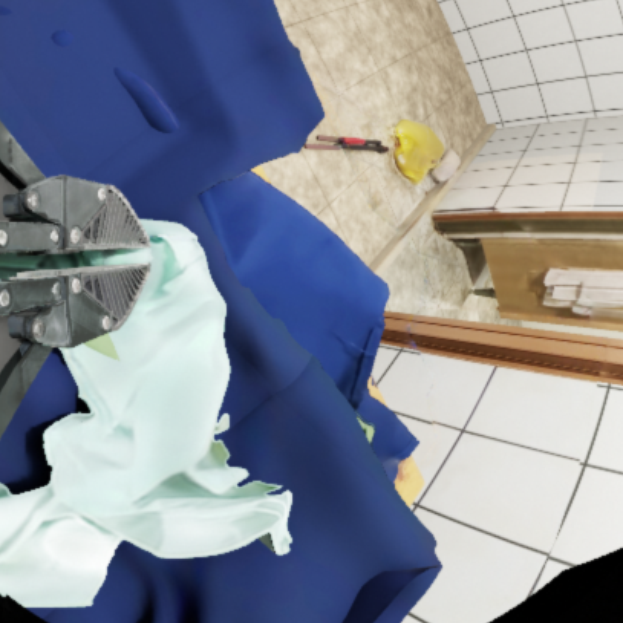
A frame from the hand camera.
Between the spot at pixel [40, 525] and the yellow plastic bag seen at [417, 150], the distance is 196 centimetres.
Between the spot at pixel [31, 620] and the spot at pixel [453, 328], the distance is 126 centimetres.
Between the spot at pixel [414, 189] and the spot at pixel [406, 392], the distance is 114 centimetres.
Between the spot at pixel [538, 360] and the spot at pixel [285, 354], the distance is 98 centimetres.
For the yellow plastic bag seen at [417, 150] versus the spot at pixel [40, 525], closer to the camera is the spot at pixel [40, 525].
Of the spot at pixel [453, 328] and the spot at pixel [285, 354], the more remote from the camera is the spot at pixel [453, 328].
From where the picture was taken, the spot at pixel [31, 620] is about 1 centimetre away.
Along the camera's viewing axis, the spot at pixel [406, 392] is 116 centimetres out.
